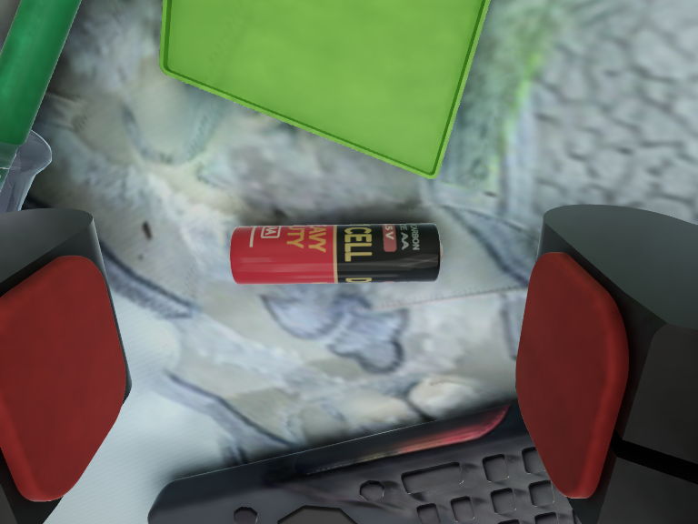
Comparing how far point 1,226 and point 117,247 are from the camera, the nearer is point 1,226.
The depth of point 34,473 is 65 millimeters.
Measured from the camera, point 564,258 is 73 millimeters away.
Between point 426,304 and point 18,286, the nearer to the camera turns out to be point 18,286.
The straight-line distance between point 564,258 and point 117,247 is 104 millimeters.
